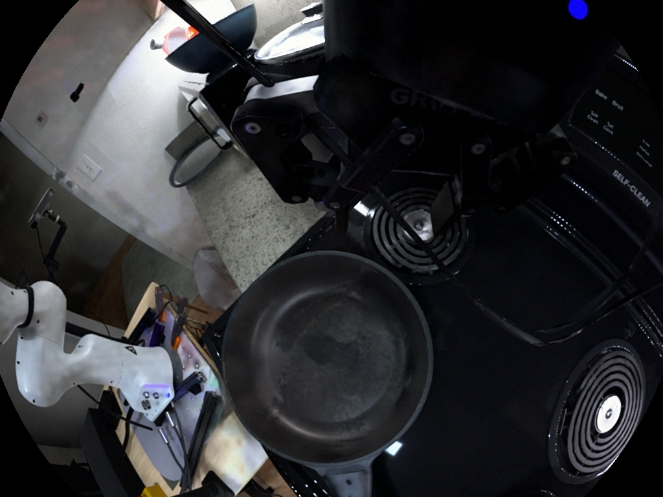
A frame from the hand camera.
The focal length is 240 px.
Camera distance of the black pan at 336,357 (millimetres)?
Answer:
301
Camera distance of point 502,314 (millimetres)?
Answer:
268
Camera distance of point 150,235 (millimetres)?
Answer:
1001
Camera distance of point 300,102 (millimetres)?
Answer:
70
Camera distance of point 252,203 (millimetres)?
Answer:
587
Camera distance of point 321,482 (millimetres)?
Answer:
234
